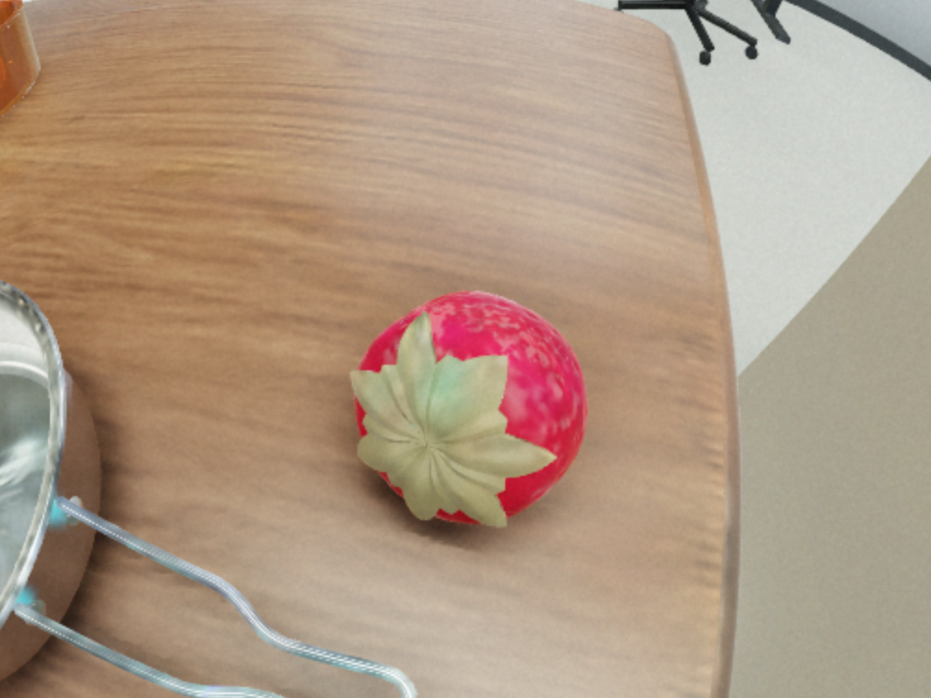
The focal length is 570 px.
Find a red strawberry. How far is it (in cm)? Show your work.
Position in the image: (493, 447)
Endpoints: (392, 323), (549, 490)
Apparent size = sqrt((549 - 392)^2 + (490 - 323)^2) = 229 px
True size ≈ 3.6 cm
Distance from the camera = focal length * true size / apparent size = 570 * 3.6 / 229 = 9.0 cm
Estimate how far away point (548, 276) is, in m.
0.140
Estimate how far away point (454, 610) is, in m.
0.105
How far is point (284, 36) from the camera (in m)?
0.191
